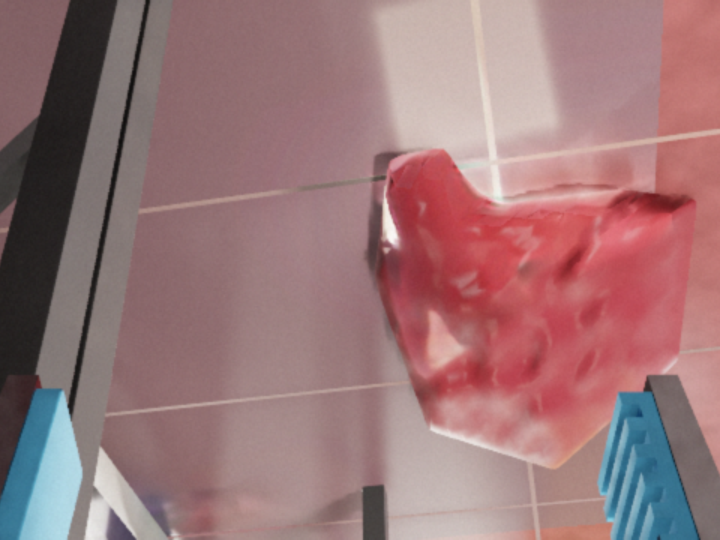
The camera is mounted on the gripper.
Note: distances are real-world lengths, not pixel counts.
the spot at pixel <123, 23>–the spot at pixel <92, 375> distance ... 0.269 meters
the spot at pixel <716, 369> to the spot at pixel <695, 378> straight line ... 0.033 meters
range offset the spot at pixel <683, 197> behind the spot at pixel <71, 170> ... 0.617 meters
depth at the spot at pixel <695, 378> ... 1.539 meters
the spot at pixel <123, 23> depth from viewpoint ... 0.736 meters
deeper object, the spot at pixel <665, 33> vs the spot at pixel <92, 375> ... The spot at pixel <665, 33>
